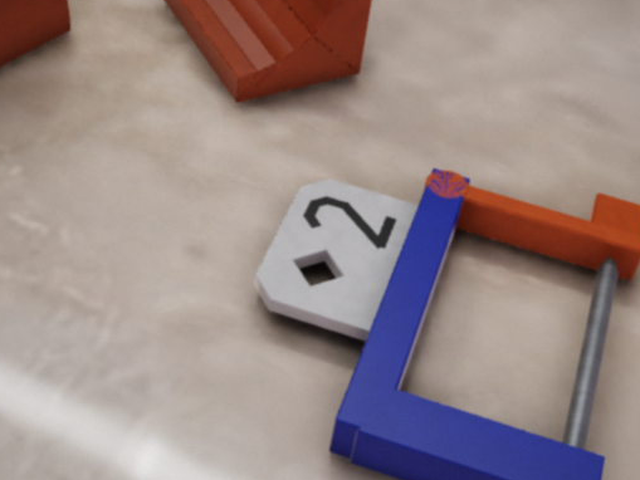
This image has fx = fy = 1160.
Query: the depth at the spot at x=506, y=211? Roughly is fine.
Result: ~29 centimetres
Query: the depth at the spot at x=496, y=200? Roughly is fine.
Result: ~29 centimetres
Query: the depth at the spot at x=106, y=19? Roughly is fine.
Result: ~35 centimetres
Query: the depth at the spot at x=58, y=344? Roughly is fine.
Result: ~26 centimetres
